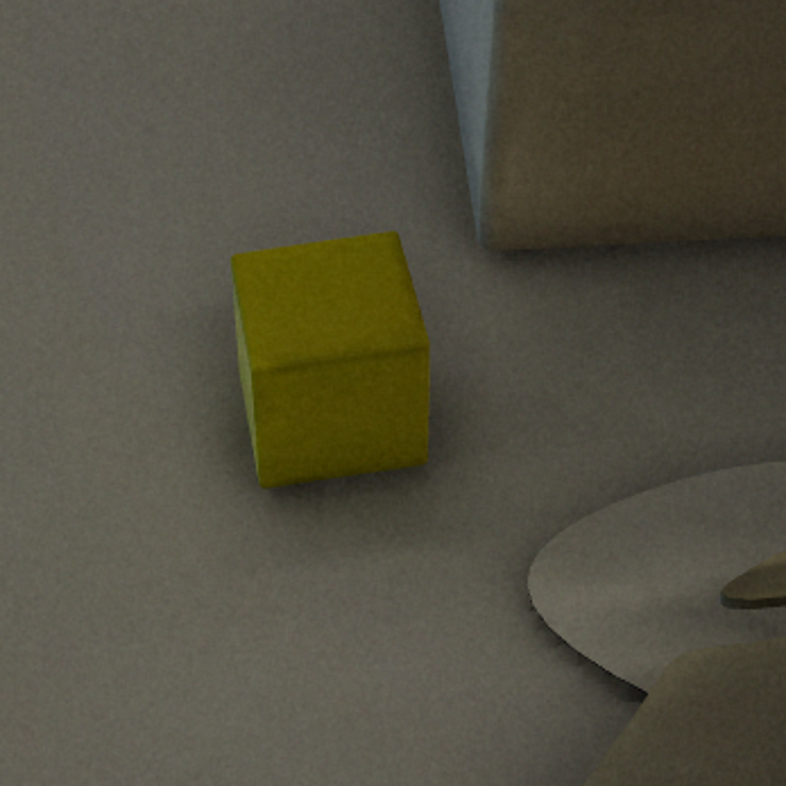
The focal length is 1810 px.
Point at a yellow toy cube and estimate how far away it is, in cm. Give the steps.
Pixel: (322, 422)
Edges: (317, 242), (351, 475)
Size in the image = sqrt((351 - 317)^2 + (475 - 242)^2) = 235 px
Real size ≈ 4.1 cm
Depth = focal length * real size / size in the image = 1810 * 4.1 / 235 = 31.6 cm
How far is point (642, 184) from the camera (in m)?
0.344
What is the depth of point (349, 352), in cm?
29.6
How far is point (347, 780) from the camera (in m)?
0.275
